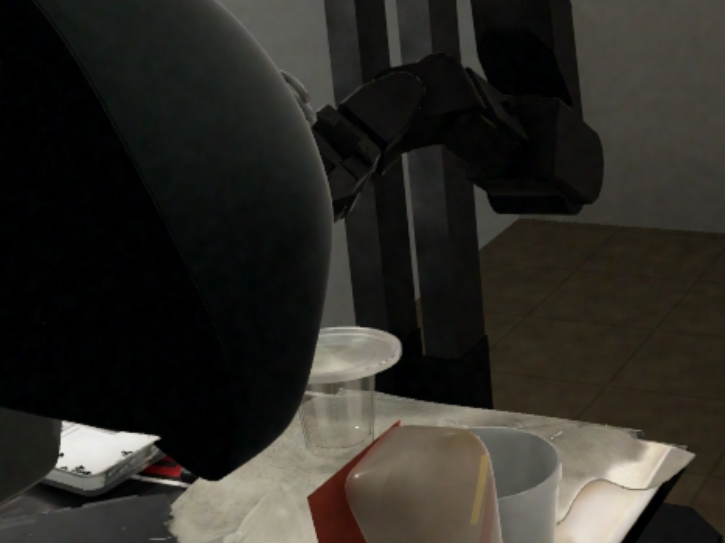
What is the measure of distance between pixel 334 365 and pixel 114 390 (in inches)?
18.94

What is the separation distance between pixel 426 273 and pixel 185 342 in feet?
3.317

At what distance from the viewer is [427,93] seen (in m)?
1.363

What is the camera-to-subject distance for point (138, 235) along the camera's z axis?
36.07 inches

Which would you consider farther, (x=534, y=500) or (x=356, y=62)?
(x=356, y=62)

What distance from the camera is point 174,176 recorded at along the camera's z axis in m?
0.680

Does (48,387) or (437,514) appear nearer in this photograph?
(48,387)

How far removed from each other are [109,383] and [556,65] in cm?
88.3

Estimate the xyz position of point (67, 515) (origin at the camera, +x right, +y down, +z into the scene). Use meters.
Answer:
(-0.236, 0.196, 1.220)

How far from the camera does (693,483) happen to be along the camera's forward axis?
2.696m

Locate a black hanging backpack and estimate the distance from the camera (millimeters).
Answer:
(117,211), 931 millimeters

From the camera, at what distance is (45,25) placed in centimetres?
89.8

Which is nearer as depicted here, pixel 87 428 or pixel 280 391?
pixel 280 391

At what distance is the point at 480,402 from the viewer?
189.1 centimetres

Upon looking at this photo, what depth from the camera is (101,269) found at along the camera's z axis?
0.888 meters

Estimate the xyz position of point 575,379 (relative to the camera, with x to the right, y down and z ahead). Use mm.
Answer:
(440, 223, 3154)

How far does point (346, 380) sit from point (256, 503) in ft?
0.394

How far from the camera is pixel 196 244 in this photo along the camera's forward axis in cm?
67.7
